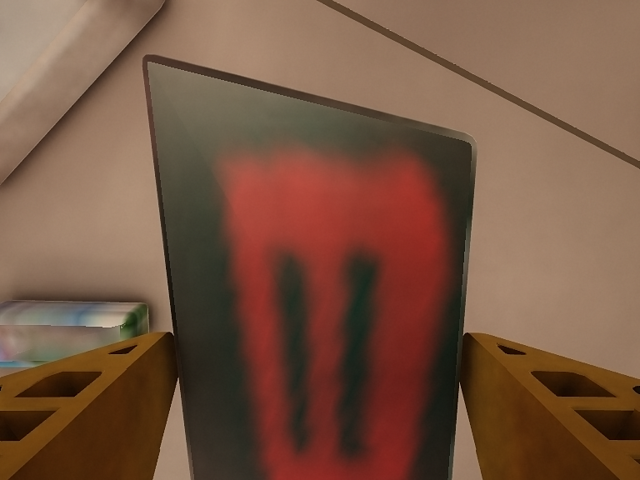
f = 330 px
camera range to pixel (557,351) (meters):
0.197
Euclidean pixel (251,466)–pixel (307,301) (meters):
0.054
real distance pixel (344,373) to pixel (319,401) (meters):
0.011
